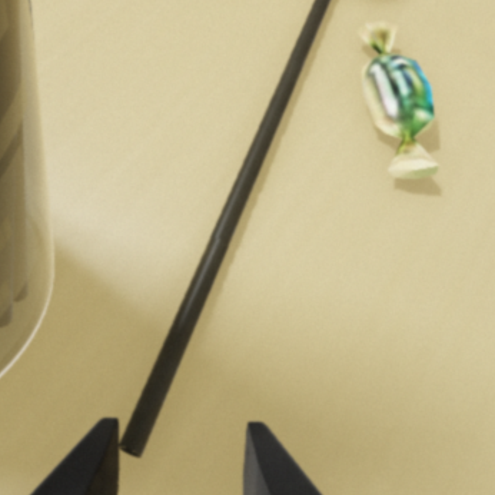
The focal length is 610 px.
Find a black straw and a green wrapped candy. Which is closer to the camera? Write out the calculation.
Black straw: at (198, 296), depth ~ 15.9 cm
Green wrapped candy: at (402, 106), depth ~ 19.5 cm
Compare the depths: 15.9 < 19.5
Closer: black straw
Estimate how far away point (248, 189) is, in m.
0.181
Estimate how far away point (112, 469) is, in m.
0.099
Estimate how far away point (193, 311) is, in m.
0.157
